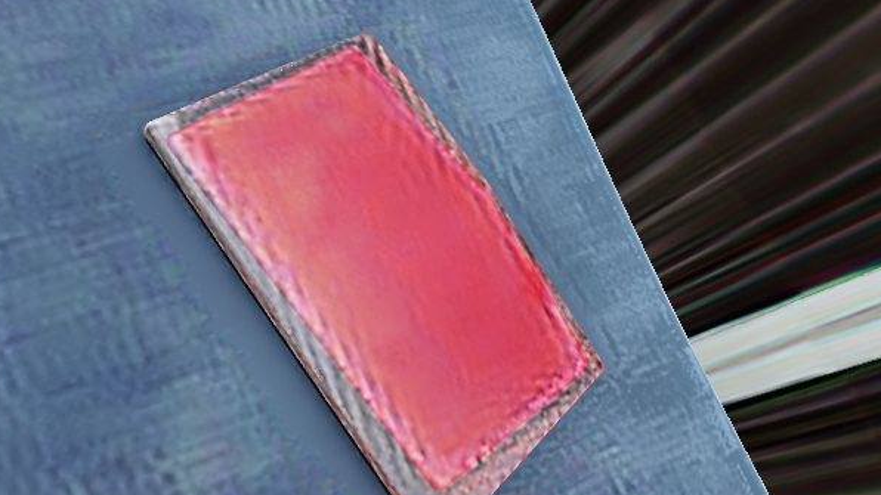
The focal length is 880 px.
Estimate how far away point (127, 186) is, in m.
0.21
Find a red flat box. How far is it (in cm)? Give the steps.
Position in the image: (339, 244)
Edges: (258, 76), (521, 461)
Span in the image = sqrt((521 - 258)^2 + (461 - 76)^2) = 466 px
True span ≈ 12.2 cm
Depth = focal length * true span / span in the image = 880 * 12.2 / 466 = 23.0 cm
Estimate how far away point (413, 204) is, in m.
0.24
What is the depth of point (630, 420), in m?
0.27
